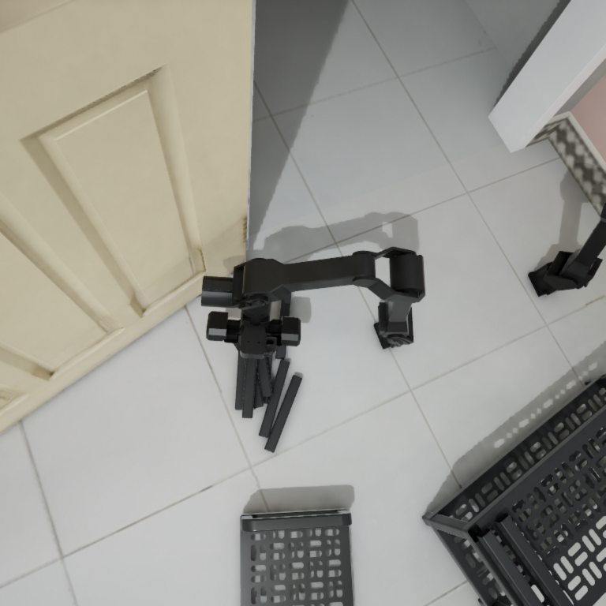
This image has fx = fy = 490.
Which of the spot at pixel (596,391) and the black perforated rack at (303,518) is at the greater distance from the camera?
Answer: spot at pixel (596,391)
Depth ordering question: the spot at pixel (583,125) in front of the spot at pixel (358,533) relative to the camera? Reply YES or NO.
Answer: NO
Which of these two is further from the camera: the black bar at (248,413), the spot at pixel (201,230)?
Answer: black bar at (248,413)
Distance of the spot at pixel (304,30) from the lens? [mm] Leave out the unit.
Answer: 1434
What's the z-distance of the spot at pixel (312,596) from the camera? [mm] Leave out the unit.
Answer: 991
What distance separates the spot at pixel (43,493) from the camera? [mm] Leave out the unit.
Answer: 990
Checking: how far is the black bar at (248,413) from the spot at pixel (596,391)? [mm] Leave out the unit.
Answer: 802
